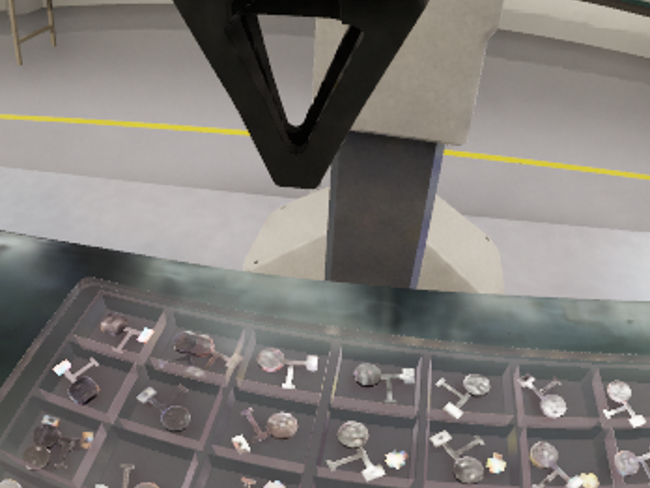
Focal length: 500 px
Which is closest to the camera between point 555,214 and point 649,477?
Point 649,477.
Which is closer: point 441,258, point 346,83?
Point 346,83.
Who is nearer to the camera, point 370,311 or point 527,174?
Point 370,311.
i need the depth for point 550,386
21.7 cm.
